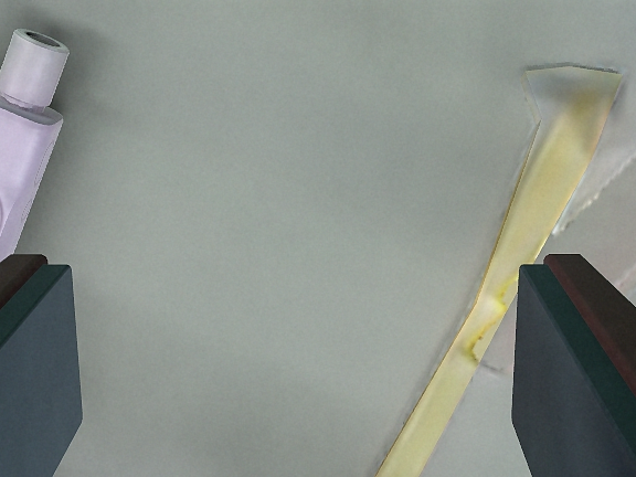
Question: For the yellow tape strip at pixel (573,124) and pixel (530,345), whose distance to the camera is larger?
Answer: yellow tape strip at pixel (573,124)

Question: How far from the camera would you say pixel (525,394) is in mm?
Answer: 109

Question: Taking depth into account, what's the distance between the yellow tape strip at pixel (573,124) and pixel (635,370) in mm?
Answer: 95

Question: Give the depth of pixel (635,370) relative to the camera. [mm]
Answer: 82

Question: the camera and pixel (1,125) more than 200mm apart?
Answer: no

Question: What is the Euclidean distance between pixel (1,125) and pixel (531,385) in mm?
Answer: 96

